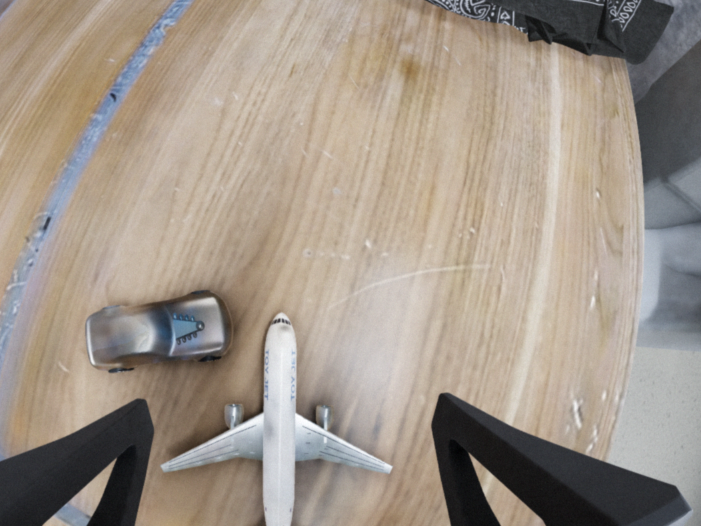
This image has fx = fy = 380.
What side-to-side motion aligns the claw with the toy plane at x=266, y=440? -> 0.6 inches left
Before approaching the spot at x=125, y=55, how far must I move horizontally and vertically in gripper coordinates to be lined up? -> 5.7 inches left, then 6.1 inches up
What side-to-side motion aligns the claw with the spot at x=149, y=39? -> 5.0 inches left
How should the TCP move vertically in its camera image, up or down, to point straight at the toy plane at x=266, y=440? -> Down
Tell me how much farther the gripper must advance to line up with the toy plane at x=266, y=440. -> 2.3 inches
